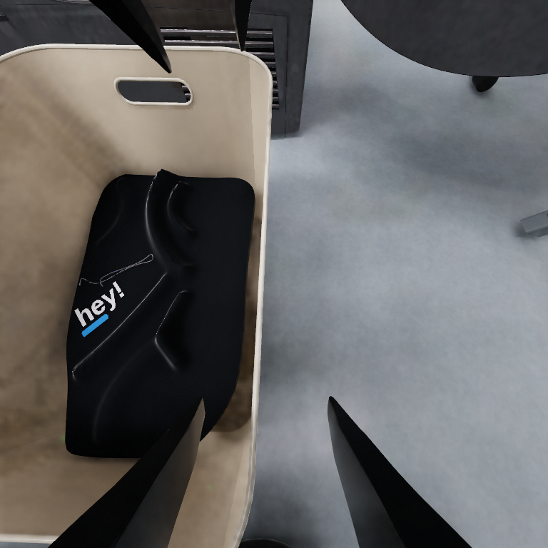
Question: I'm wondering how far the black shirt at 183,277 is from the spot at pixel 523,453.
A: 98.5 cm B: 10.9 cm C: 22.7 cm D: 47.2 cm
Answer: D

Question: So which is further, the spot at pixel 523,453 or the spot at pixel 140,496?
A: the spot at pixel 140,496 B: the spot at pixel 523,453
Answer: B

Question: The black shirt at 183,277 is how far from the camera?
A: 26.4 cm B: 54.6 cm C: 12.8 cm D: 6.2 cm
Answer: A

